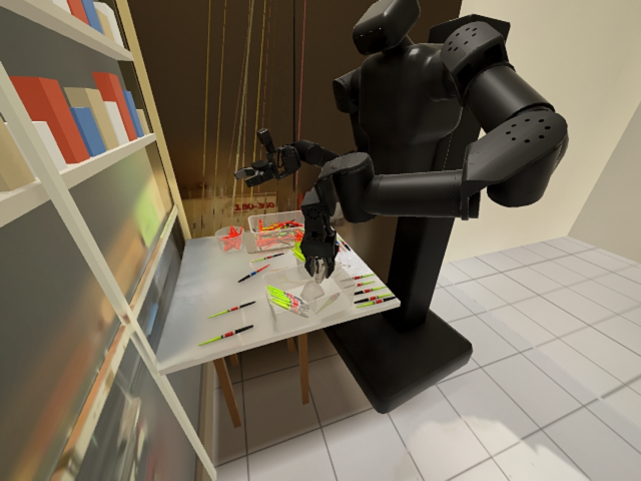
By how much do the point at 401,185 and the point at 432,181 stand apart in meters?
0.048

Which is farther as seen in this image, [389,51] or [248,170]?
[248,170]

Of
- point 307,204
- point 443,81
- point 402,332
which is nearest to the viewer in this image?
point 307,204

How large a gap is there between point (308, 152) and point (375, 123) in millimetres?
259

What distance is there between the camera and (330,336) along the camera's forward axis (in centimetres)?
128.1

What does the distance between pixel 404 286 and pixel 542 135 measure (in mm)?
867

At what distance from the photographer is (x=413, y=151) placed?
0.724 m

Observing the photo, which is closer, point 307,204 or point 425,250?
point 307,204

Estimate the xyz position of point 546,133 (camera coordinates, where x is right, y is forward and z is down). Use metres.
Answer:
(0.279, 0.302, -0.132)

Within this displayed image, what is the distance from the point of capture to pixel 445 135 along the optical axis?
740mm

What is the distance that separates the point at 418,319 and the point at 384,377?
0.350 metres

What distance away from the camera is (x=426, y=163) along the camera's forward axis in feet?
2.526

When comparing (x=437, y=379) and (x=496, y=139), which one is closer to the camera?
(x=496, y=139)

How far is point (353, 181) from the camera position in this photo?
434 mm

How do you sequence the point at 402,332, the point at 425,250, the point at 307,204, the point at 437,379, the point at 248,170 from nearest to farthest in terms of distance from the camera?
the point at 307,204
the point at 248,170
the point at 425,250
the point at 437,379
the point at 402,332

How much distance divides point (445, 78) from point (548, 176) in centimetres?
34.0

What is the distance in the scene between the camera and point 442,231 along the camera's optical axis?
0.989 metres

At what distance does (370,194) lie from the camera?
44.0 centimetres

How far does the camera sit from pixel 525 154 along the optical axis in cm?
30.2

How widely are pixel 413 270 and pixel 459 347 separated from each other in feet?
1.521

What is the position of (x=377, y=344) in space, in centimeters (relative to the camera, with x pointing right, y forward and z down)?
(26.6, 115.0, 48.6)

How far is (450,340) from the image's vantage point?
1172 millimetres

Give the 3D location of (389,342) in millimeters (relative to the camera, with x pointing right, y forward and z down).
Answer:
(325, 1160, 481)
